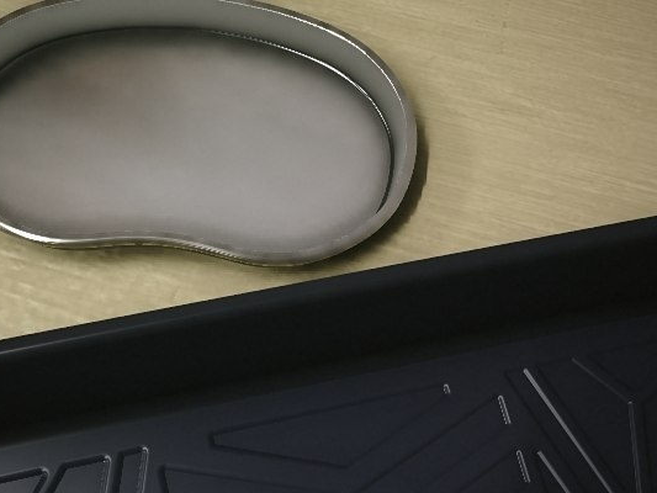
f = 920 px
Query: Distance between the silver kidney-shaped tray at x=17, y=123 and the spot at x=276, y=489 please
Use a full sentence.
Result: The spot at x=276, y=489 lies at a distance from the silver kidney-shaped tray at x=17, y=123 of about 7.5 in.
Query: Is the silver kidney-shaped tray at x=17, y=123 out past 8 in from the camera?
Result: Yep
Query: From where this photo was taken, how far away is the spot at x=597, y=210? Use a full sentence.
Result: The distance from the camera to the spot at x=597, y=210 is 15.9 in.
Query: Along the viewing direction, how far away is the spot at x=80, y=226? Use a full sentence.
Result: The spot at x=80, y=226 has a depth from the camera of 14.7 in.
